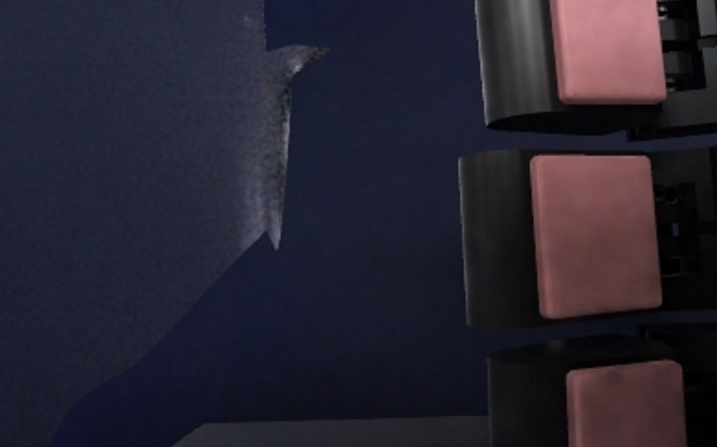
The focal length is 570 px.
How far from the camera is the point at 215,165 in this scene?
0.216m

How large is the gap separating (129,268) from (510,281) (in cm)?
15.9

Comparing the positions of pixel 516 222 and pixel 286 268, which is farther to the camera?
pixel 286 268

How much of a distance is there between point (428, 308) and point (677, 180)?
0.353 ft

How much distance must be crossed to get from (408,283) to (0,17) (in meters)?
0.212

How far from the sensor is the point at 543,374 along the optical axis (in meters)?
0.077

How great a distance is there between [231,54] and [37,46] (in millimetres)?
83

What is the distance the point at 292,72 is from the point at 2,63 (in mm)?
120

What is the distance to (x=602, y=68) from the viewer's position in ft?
0.254

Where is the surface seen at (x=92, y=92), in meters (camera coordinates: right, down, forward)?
(-0.101, -0.051, 0.238)

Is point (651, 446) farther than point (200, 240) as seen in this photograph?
No

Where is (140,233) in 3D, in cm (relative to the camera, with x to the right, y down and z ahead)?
(-7.3, 0.3, 21.0)

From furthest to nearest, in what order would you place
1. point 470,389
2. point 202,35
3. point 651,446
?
1. point 202,35
2. point 470,389
3. point 651,446

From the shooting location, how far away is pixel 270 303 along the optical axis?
194 mm

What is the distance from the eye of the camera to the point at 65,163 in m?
0.226

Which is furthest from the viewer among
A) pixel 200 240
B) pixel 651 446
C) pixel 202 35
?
pixel 202 35

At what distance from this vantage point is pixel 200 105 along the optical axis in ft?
0.744

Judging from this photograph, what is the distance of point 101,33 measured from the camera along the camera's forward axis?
0.251 m

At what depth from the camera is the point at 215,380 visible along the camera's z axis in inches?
7.32

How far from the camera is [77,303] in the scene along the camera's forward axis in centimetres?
20.4

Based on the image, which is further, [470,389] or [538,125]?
[470,389]

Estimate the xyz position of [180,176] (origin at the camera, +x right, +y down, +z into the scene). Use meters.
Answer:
(-0.062, -0.017, 0.216)
